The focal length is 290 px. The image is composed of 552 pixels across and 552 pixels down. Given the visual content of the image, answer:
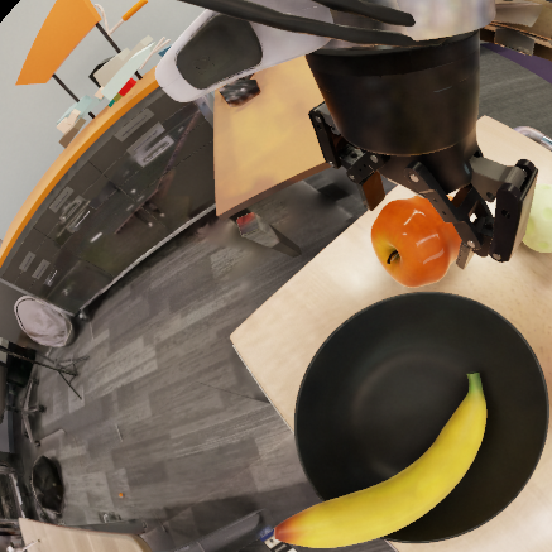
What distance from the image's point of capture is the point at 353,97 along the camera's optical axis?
93mm

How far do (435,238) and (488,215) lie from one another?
48 mm

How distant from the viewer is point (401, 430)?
7.67 inches

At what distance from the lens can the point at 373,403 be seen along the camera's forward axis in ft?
0.702

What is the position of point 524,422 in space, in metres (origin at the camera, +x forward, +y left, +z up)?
(0.126, -0.164, -0.099)

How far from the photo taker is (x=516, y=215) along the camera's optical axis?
96mm

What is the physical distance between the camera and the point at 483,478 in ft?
0.433

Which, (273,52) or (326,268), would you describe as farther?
(326,268)

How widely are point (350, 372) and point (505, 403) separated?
12.8cm

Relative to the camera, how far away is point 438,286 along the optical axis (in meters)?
0.234

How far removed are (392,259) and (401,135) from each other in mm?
141

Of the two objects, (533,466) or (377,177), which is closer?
(533,466)

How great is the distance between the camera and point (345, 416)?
0.693 ft

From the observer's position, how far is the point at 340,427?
0.205 m

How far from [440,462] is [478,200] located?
6.50 inches

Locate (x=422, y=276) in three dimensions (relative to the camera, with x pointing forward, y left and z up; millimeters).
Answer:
(199, -109, 1)

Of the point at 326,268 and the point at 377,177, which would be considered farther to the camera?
the point at 326,268
